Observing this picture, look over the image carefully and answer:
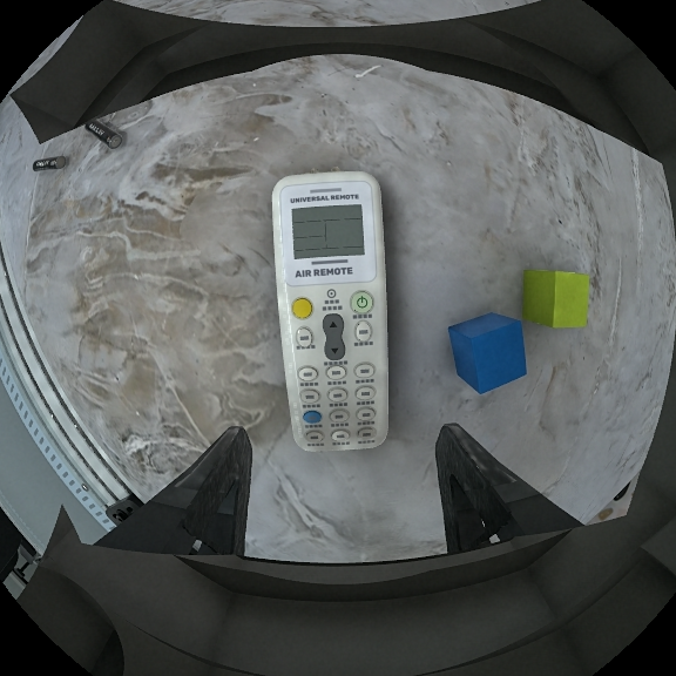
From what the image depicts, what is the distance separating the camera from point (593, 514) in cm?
20.1

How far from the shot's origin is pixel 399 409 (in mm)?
158

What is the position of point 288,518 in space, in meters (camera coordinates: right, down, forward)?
(-0.036, 0.129, 0.176)

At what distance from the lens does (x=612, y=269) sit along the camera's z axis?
14.0 cm

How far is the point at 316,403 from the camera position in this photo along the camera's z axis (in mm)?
129

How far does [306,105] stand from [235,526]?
195 mm

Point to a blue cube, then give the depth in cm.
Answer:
(484, 346), 12.0 cm

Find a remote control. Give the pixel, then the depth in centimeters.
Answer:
(338, 318), 11.9 centimeters

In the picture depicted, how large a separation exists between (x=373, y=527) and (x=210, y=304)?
188 millimetres

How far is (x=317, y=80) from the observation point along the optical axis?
0.116 meters

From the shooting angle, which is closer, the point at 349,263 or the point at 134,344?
the point at 349,263

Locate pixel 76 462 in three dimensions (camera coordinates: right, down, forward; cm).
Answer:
(-24.6, 11.6, 17.2)

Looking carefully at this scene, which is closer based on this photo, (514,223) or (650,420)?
(514,223)

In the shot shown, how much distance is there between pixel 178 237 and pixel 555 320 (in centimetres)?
20.4

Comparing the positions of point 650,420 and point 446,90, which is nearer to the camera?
point 446,90

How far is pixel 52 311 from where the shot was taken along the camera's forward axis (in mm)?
140

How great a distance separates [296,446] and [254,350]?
63mm

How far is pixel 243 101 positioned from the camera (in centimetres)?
11.7

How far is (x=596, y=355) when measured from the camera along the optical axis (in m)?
0.154

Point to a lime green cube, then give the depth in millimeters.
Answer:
[549,293], 119 millimeters
